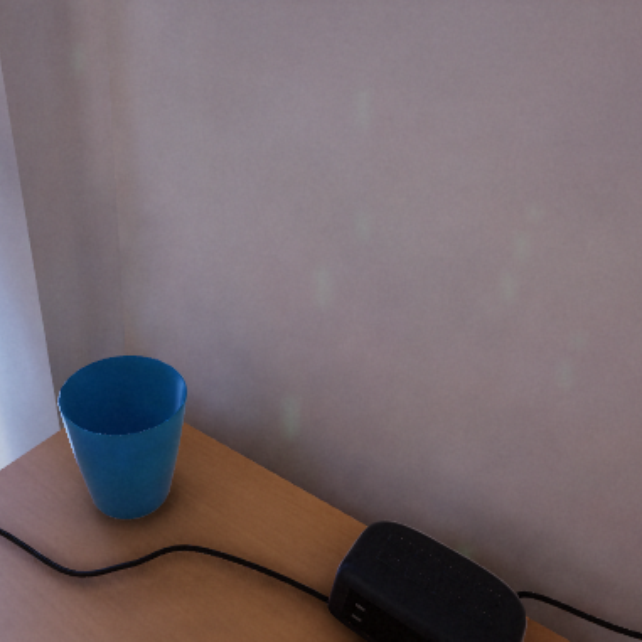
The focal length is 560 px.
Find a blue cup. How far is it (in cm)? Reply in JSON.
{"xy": [112, 398], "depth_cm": 38.0}
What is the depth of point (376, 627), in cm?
29.5
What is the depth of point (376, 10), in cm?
27.6
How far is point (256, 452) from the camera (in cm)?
47.2
